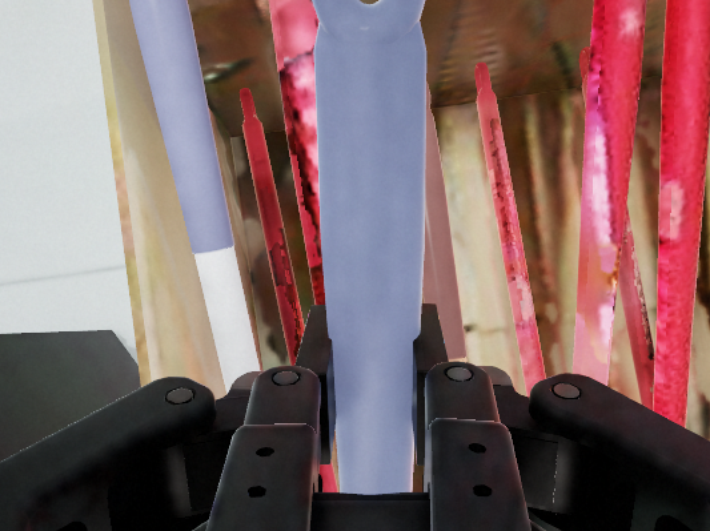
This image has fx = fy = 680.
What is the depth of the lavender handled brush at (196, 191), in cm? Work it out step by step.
Real size ~ 1.8 cm
Edges: (178, 196), (223, 186)
Size in pixels = sqrt((223 - 178)**2 + (196 - 186)**2) = 46 px
Depth = focal length * real size / size in pixels = 680 * 1.8 / 46 = 26.6 cm
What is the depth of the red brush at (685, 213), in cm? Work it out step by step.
Real size ~ 1.8 cm
Edges: (659, 212), (701, 214)
Size in pixels = sqrt((701 - 659)**2 + (214 - 212)**2) = 42 px
Depth = focal length * real size / size in pixels = 680 * 1.8 / 42 = 29.1 cm
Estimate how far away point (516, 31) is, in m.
0.405
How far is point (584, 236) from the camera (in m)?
0.296
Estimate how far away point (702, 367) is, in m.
0.522
